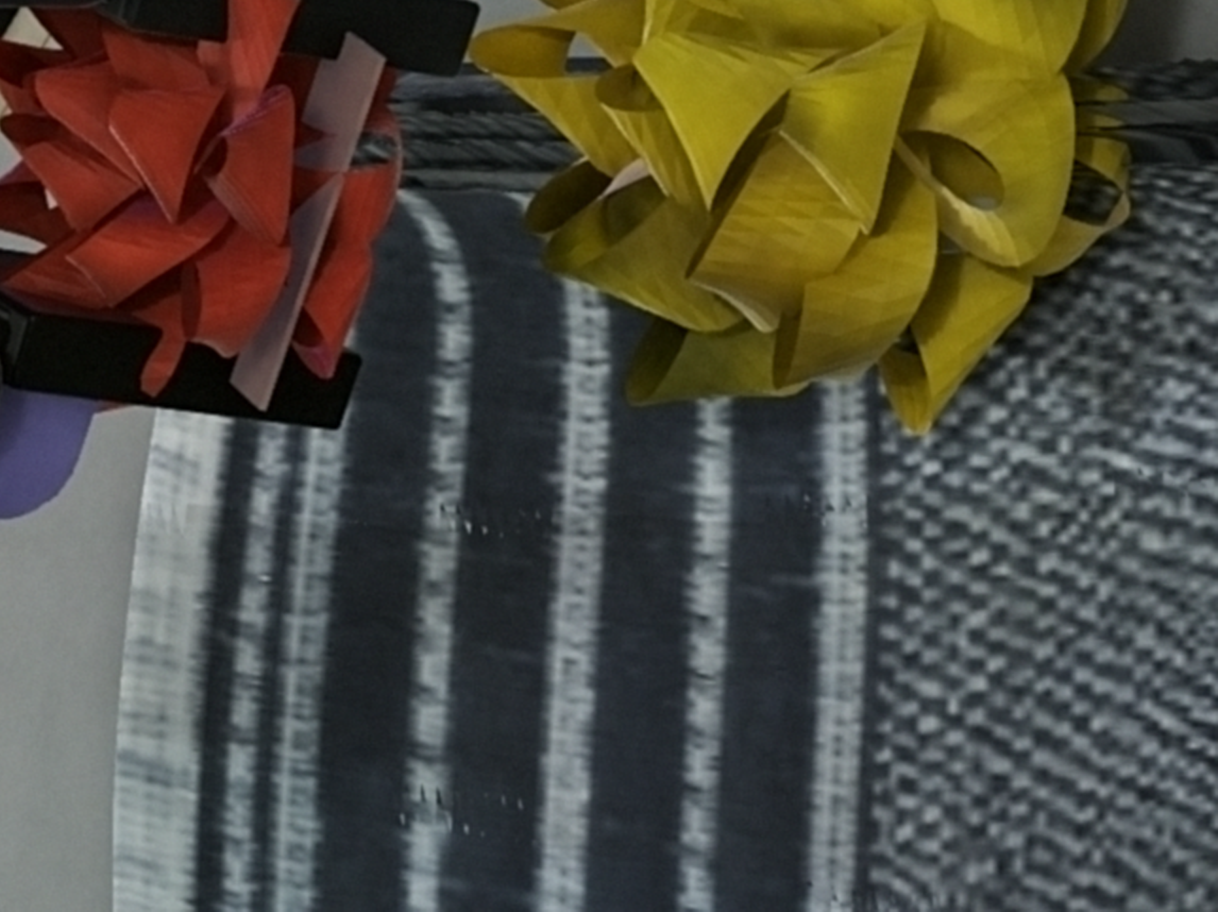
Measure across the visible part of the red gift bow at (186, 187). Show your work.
Actual span ≈ 3.8 cm
Edges: (14, 286), (394, 69)
Span in the image = sqrt((394 - 14)^2 + (286 - 69)^2) = 438 px
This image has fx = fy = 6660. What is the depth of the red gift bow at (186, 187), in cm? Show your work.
Distance = focal length * actual span / span in the image = 6660 * 3.8 / 438 = 57.8 cm
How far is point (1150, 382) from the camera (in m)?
0.637
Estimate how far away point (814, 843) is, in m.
0.663
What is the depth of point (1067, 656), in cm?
64.1
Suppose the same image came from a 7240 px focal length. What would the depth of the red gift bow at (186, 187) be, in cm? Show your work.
Distance = focal length * actual span / span in the image = 7240 * 3.8 / 438 = 62.8 cm
